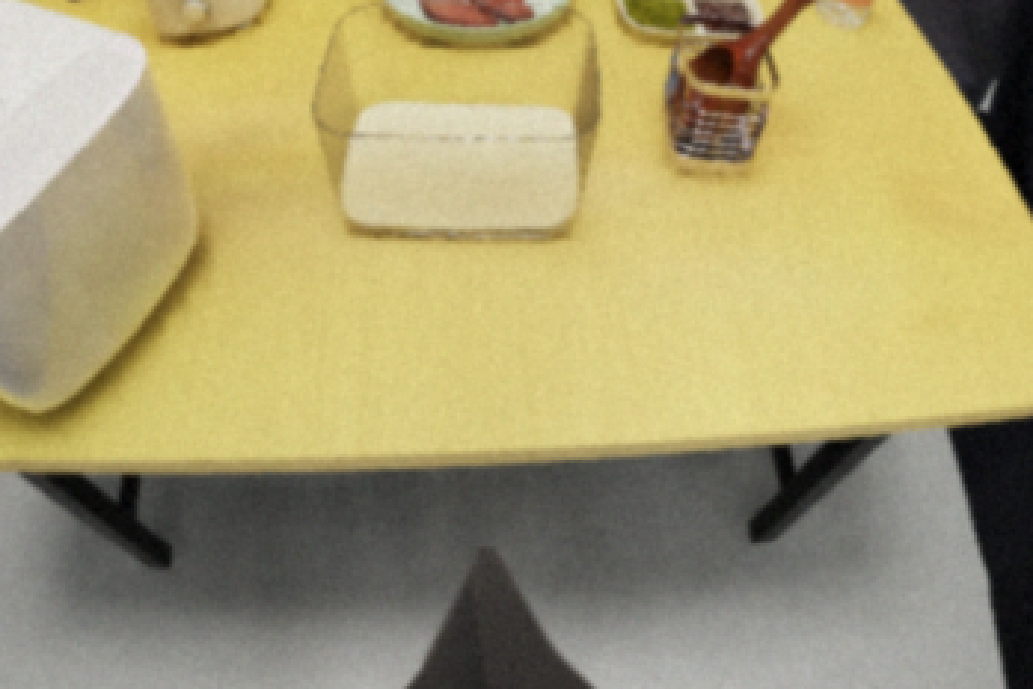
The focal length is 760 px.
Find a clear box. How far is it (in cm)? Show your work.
Location: (420, 194)
Endpoints: (312, 118), (598, 118)
Apparent size = 598 - 312 = 286 px
Actual size ~ 20.9 cm
Distance = focal length * actual size / apparent size = 760 * 20.9 / 286 = 55.5 cm
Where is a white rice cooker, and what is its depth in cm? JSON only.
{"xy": [57, 164], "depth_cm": 36.9}
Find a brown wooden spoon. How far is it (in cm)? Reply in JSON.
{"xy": [725, 63], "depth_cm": 61.5}
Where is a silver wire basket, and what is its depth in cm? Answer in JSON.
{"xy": [693, 155], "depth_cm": 62.2}
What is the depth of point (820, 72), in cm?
71.6
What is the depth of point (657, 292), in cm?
56.2
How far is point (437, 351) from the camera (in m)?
0.53
